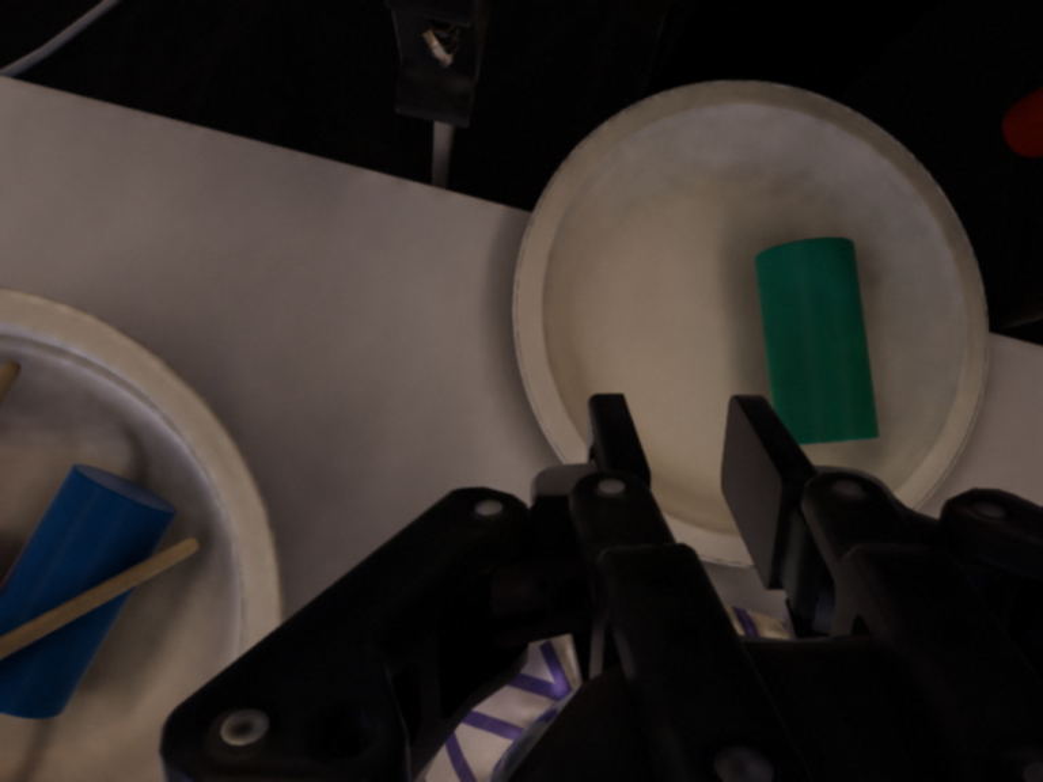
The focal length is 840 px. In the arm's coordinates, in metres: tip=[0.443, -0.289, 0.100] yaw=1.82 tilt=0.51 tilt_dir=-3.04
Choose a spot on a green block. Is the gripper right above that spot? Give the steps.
Green block: at (837, 352)
Going straight down, the gripper lands at: (596, 449)
Error right in the image ~ 0.067 m
Error up in the image ~ 0.027 m
Image right, in the arm's axes = (cos(yaw), sin(yaw)) = (cos(1.82), sin(1.82)) = (-0.247, 0.969)
Image up, in the arm's axes = (-sin(yaw), cos(yaw)) = (-0.969, -0.247)
Move = error right * image right + error up * image up = 0.067 * (-0.247, 0.969) + 0.027 * (-0.969, -0.247) = (-0.043, 0.058) m
Target = tip + move = (0.443, -0.289) + (-0.043, 0.058) = (0.400, -0.231) m
Distance to move = sqrt((-0.043)**2 + 0.058**2) = 0.072 m
Lined up (within 0.02 m)? 0.072 >= 0.02, so no
